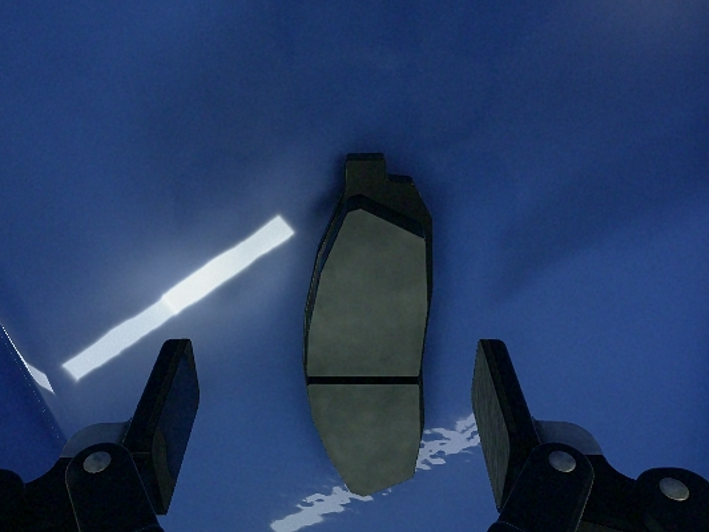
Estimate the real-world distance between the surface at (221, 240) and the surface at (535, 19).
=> approximately 9.8 centimeters
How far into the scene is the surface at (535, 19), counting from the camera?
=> approximately 14.2 centimeters
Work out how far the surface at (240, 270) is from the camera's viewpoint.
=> approximately 17.4 centimeters
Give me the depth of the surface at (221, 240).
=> approximately 16.9 centimeters
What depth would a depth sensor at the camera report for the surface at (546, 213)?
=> approximately 16.5 centimeters
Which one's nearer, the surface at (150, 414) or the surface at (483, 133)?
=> the surface at (150, 414)
